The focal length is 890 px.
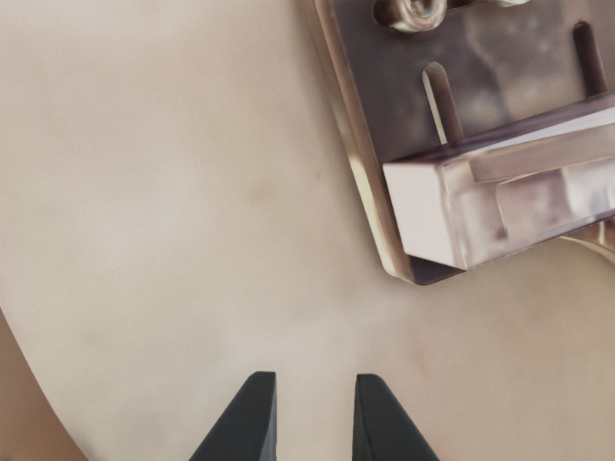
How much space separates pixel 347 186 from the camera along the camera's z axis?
15.1cm

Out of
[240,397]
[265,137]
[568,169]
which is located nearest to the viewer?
[240,397]

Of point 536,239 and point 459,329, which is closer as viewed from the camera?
point 536,239

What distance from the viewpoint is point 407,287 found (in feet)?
0.512

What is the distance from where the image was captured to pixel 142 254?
0.464 ft

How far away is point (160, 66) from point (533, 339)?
0.084 m

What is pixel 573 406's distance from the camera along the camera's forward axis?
6.66 inches

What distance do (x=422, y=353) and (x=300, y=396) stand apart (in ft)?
0.076

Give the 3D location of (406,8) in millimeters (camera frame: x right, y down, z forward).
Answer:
(15, -33, 131)

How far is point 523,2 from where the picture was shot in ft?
0.451

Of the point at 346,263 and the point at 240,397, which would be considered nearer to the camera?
the point at 240,397

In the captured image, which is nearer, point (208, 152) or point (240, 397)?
point (240, 397)

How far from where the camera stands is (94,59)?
5.36 inches

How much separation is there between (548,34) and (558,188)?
0.033 metres

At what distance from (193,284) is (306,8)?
4.8 centimetres

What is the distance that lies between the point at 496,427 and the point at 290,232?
5.4 centimetres

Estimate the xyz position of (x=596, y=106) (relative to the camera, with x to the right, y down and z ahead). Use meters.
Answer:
(0.044, -0.019, 0.135)

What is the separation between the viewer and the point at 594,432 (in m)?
0.171

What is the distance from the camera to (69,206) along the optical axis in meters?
0.137

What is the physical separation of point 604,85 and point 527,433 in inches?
2.57

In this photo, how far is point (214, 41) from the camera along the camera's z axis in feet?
0.464

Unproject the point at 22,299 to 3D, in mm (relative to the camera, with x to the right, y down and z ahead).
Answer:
(-44, 11, 137)

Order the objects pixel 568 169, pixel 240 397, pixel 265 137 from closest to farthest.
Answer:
1. pixel 240 397
2. pixel 568 169
3. pixel 265 137
